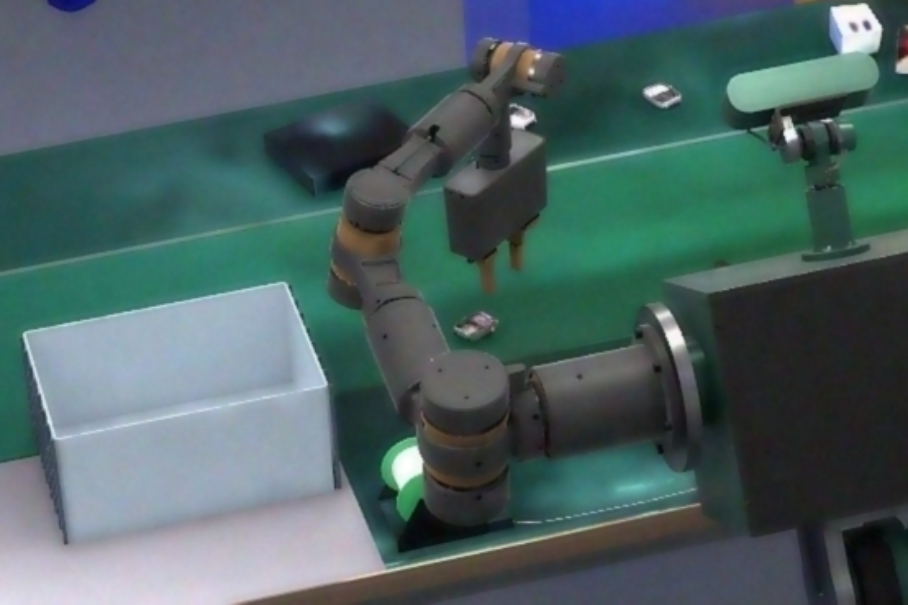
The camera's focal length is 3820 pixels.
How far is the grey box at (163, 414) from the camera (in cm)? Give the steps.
Physical size ≈ 32.1 cm
Opposite edges: (36, 440), (327, 381)
Apparent size = √((327 - 36)² + (440 - 381)²) = 297 px
Distance = focal length × physical size / apparent size = 3820 × 32.1 / 297 = 412.9 cm
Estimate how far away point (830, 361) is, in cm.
365.9
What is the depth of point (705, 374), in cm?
368.1
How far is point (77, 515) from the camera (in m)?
4.105
